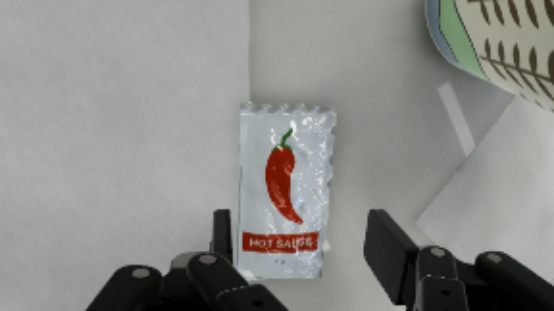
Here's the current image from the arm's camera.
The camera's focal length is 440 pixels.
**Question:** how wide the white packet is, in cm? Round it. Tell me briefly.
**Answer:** Probably around 4 cm.

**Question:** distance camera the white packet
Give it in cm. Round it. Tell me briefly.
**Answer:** Roughly 20 cm.

